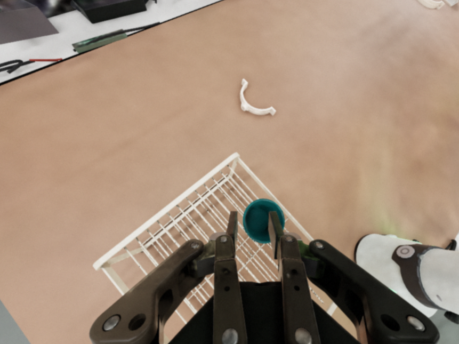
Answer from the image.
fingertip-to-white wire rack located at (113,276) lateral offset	193 millimetres to the left
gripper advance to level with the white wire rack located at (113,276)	38 millimetres
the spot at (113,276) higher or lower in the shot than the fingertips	lower
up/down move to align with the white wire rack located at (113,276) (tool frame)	116 millimetres down
